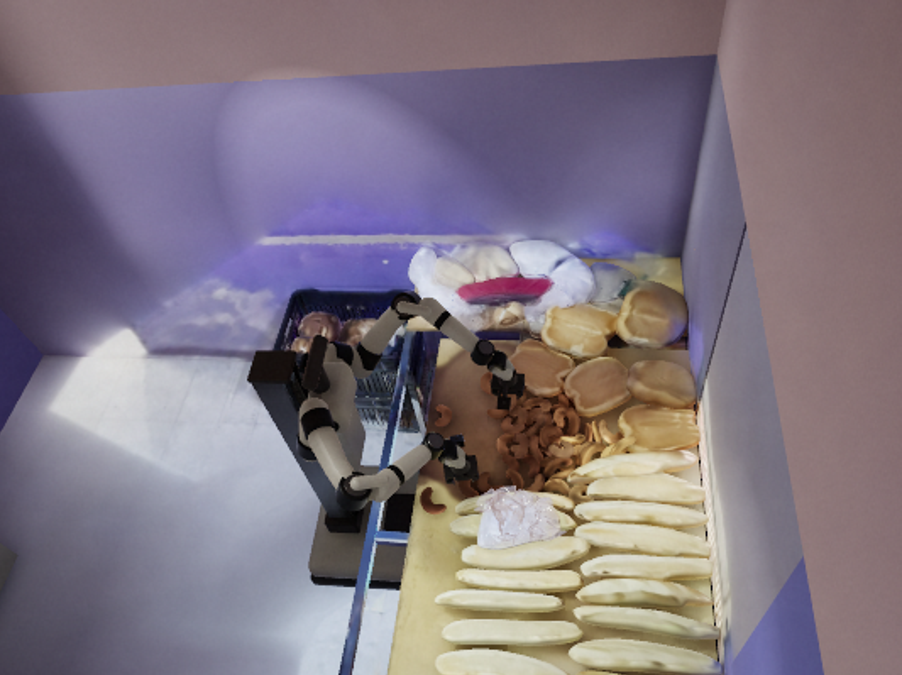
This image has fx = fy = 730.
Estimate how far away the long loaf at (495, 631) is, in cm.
194.3
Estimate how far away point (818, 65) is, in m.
1.21
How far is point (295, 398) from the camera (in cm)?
220.2
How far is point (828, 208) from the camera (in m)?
1.14
